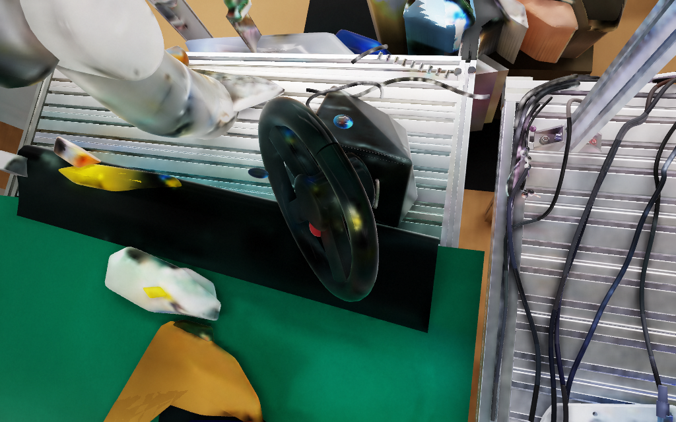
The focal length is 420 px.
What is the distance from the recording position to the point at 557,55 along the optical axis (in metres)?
1.054

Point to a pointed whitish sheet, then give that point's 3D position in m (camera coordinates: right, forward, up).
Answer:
(242, 97), at (-0.176, 0.779, 0.210)

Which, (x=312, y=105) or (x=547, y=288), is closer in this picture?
(x=547, y=288)

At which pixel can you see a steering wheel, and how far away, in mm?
(362,141), 606 mm

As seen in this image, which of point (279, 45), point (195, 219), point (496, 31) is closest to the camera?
point (195, 219)

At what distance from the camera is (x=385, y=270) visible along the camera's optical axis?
66.6 centimetres

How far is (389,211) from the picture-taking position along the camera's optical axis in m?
0.645

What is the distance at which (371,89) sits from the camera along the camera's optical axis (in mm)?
715

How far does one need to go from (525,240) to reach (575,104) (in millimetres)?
222

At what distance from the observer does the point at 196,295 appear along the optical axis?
71.5cm

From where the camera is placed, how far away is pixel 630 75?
41.5cm

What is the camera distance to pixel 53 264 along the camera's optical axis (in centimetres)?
83.1

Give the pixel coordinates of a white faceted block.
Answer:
(120, 276)

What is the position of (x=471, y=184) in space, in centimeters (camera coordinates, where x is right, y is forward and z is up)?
(43.4, 137.9, 8.5)

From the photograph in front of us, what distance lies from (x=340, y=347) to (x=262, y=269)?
186 millimetres

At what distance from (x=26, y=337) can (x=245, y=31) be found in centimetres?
86.1

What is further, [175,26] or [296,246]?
[175,26]

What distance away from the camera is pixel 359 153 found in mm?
590

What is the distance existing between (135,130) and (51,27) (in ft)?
1.588

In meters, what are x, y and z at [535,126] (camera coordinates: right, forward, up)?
(0.296, 0.633, 0.126)
